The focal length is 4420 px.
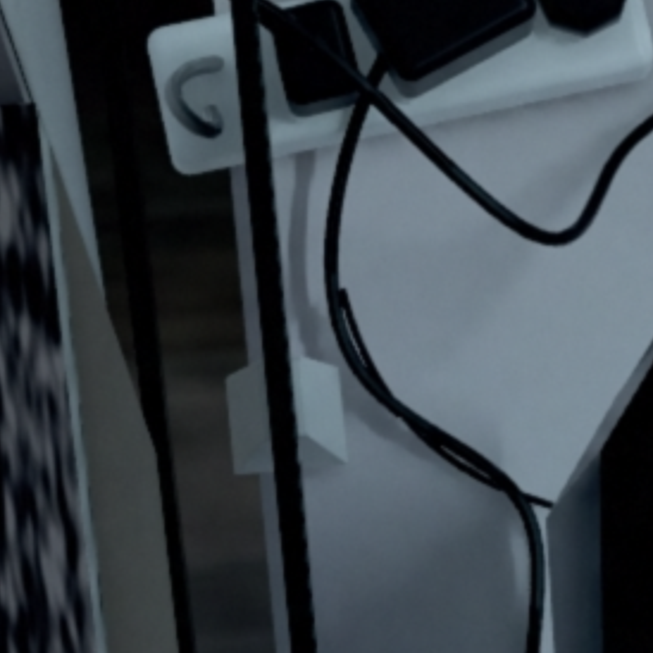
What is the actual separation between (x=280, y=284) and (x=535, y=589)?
284 mm

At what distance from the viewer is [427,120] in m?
1.795

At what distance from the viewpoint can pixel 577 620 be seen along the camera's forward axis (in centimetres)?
155.9

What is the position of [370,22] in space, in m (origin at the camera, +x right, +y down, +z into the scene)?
(0.017, -0.120, 1.746)

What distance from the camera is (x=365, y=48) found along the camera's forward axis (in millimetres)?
1783

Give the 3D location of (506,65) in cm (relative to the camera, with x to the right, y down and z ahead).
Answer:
(7.3, -10.5, 178.1)

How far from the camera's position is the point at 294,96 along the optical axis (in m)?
1.747

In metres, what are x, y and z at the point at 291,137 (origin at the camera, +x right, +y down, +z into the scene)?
(-0.014, -0.076, 1.780)

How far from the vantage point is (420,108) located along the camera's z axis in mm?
1781

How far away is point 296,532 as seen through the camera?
1.518 metres

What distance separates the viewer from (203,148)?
1778 millimetres

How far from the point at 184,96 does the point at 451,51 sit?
11.5cm

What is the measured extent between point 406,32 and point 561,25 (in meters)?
0.069

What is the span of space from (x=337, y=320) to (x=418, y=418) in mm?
51

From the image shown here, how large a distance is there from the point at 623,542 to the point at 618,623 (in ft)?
0.090

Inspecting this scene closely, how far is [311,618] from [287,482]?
0.048 meters

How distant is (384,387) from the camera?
1.776 metres

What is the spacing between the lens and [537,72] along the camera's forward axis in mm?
1781
